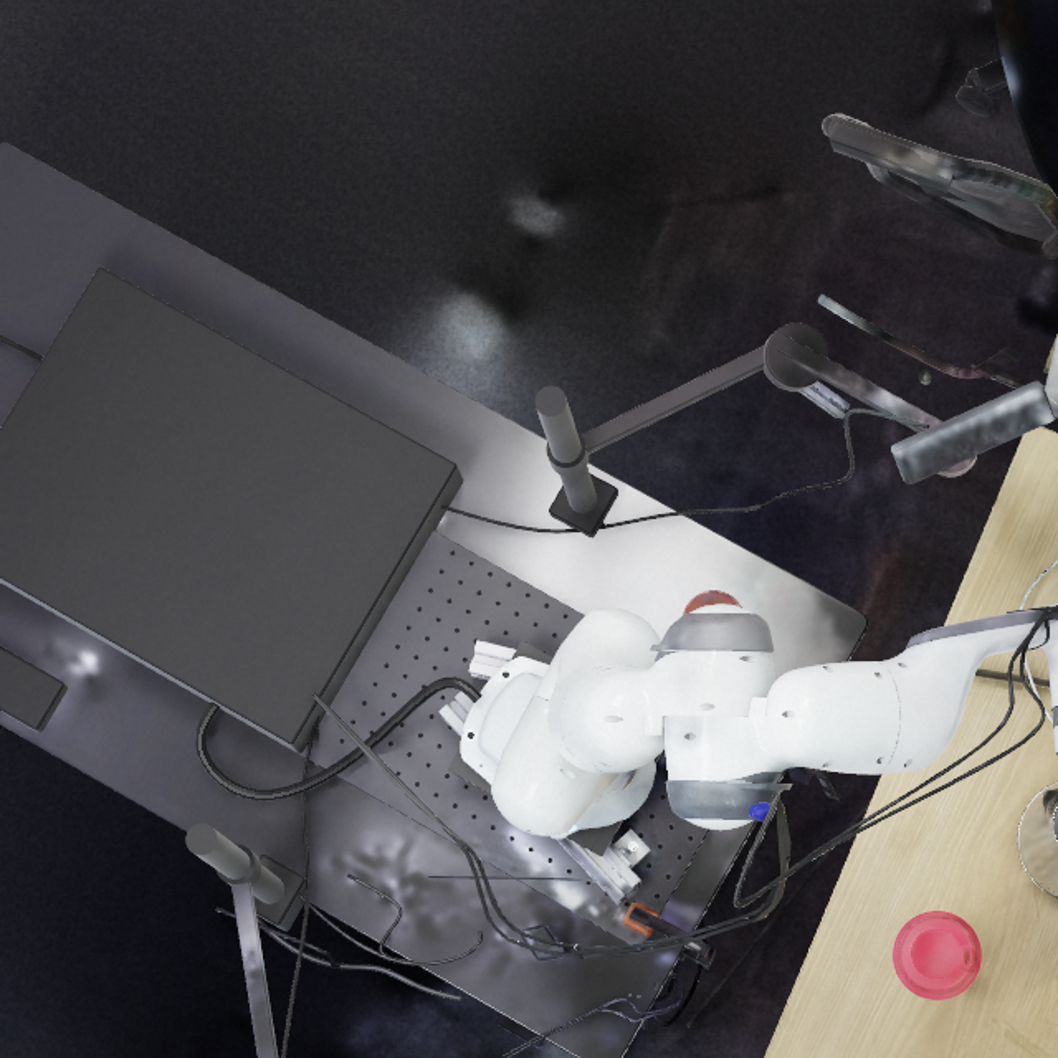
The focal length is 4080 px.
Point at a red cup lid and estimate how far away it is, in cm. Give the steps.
Pixel: (939, 943)
Edges: (892, 955), (981, 955)
Apparent size = 981 - 892 = 89 px
Physical size ≈ 9.5 cm
Depth = focal length × physical size / apparent size = 4080 × 9.5 / 89 = 435.5 cm
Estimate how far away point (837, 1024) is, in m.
4.552
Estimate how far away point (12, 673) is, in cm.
474.6
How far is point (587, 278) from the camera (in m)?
5.583
